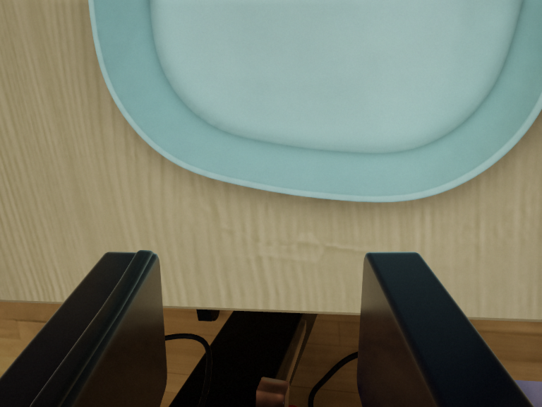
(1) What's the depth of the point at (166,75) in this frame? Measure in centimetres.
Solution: Roughly 24.6 cm
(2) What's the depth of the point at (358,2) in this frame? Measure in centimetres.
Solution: Roughly 21.2 cm
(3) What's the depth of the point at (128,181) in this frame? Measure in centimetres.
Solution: Roughly 27.6 cm
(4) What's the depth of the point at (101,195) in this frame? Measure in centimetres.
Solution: Roughly 28.3 cm
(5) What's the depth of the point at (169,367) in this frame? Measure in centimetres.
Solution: Roughly 124.8 cm
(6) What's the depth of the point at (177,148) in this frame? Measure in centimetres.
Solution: Roughly 23.2 cm
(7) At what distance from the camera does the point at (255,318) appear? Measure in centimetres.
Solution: Roughly 69.1 cm
